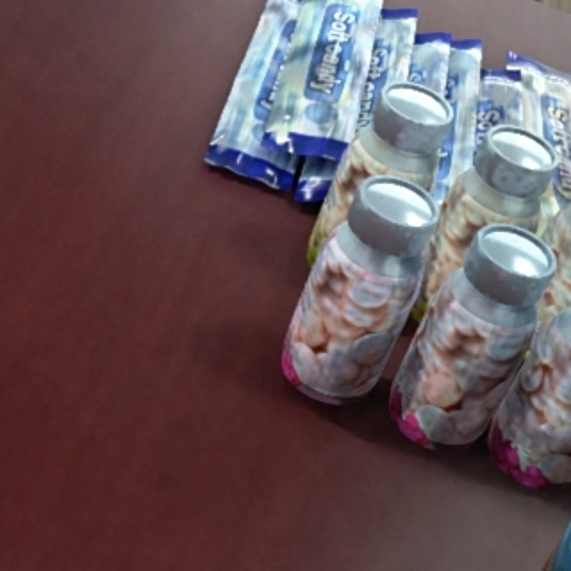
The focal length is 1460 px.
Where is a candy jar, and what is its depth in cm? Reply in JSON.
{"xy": [341, 281], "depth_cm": 48.7}
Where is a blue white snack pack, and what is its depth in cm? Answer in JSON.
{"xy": [314, 66], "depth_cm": 66.0}
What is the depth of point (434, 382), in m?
0.50
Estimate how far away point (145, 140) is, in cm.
61.4
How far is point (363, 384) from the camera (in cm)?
51.5
